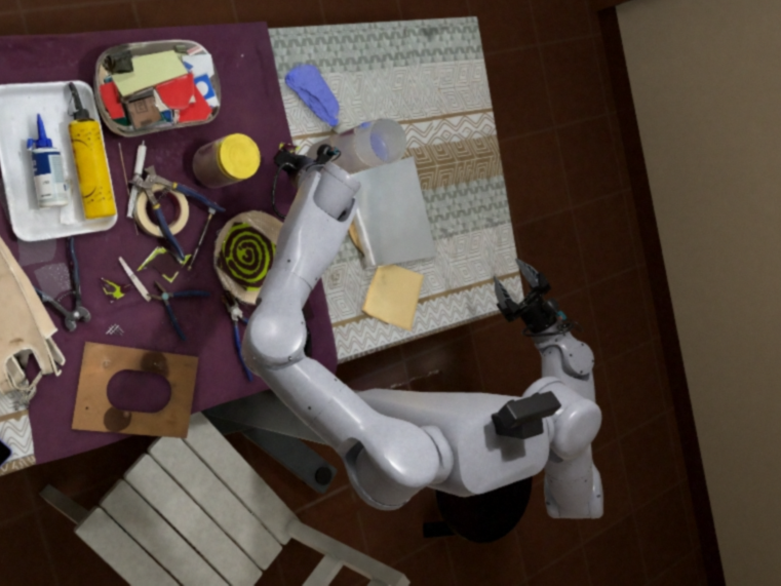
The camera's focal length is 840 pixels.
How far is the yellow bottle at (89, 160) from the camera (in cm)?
154.7
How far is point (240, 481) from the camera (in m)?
2.11
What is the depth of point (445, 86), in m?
2.09
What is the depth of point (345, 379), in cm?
281.9
